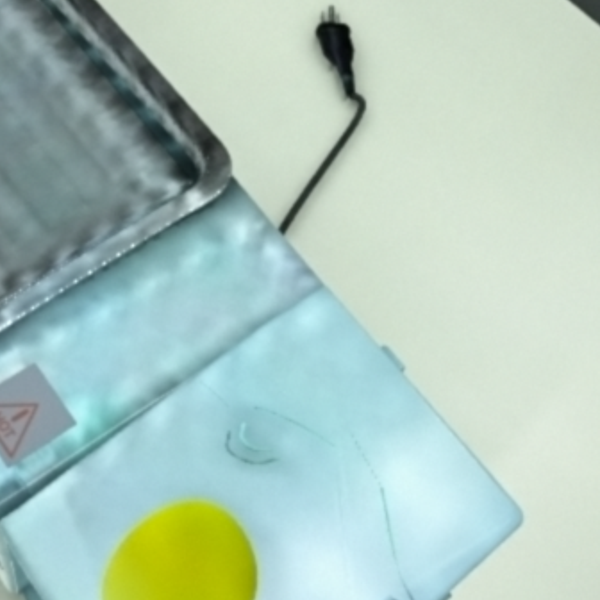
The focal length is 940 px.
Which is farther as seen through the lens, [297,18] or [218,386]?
[297,18]

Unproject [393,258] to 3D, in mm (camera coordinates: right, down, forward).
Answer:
(70, -32, 707)

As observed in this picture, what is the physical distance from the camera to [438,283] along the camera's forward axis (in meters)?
0.705

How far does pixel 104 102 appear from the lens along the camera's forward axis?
46.4cm

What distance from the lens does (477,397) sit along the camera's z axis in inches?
26.34

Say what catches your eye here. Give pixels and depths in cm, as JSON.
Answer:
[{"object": "metal tray", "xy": [18, 140], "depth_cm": 44.5}, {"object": "light blue appliance", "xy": [263, 445], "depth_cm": 39.5}]

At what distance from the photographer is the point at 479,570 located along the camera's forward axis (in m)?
0.613

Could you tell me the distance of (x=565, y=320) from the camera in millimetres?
715

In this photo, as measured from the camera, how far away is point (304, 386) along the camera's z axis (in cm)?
41.1

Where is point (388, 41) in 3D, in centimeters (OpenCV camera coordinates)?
(7.6, -22.3, 80.6)

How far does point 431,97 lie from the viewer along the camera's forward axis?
2.584 feet

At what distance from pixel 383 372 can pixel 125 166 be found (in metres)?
0.158

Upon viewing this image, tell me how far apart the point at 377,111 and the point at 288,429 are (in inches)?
16.87

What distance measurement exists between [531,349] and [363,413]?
0.320 m

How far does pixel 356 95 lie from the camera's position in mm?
757

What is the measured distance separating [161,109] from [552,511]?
0.383 meters
